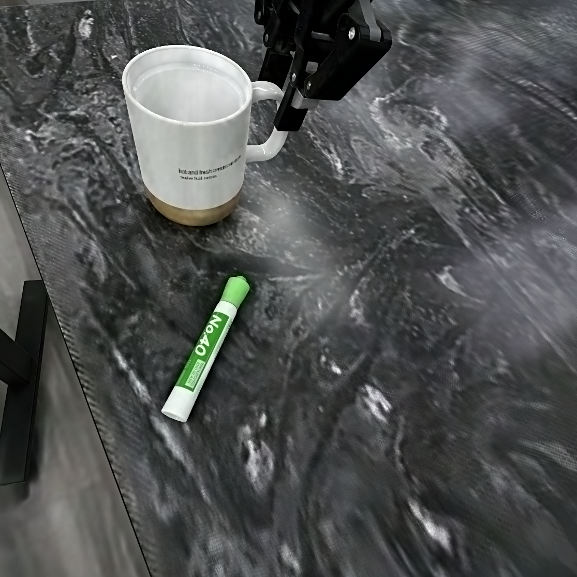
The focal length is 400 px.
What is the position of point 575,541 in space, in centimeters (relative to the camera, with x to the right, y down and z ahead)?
(20.9, 18.4, 27.7)

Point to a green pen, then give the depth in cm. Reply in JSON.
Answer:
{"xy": [201, 353], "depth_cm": 28.3}

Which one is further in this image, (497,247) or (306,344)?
(497,247)

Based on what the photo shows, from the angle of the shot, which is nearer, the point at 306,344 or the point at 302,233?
the point at 306,344

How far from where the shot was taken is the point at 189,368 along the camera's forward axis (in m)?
0.276

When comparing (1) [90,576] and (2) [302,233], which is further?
(1) [90,576]

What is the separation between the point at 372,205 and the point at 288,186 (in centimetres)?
8.9

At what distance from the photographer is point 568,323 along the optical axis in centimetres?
38.0

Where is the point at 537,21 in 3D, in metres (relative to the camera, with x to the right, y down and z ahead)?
(0.442, -0.472, 0.717)

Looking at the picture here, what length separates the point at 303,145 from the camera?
441mm

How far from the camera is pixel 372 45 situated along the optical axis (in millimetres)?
237

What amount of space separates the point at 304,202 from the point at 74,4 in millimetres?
387

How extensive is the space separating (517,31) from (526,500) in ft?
2.433

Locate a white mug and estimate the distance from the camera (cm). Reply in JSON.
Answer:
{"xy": [184, 178], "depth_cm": 29.9}

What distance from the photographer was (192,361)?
0.916 ft

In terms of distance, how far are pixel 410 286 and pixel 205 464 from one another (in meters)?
0.234

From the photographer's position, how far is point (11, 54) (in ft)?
1.414

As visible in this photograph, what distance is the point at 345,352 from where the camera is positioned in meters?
0.322

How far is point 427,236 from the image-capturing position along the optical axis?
0.405 metres
